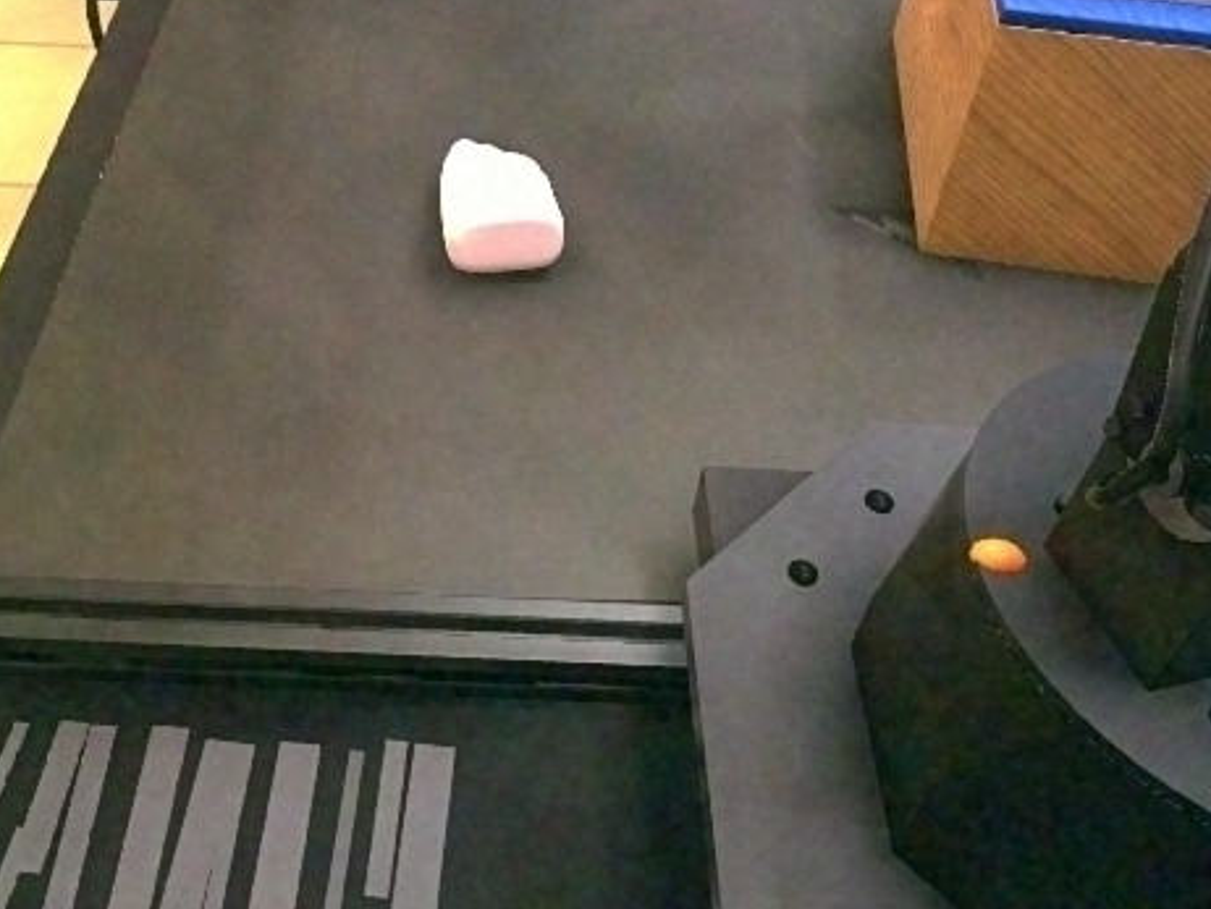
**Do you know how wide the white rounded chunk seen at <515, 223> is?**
I'd estimate 4.3 centimeters.

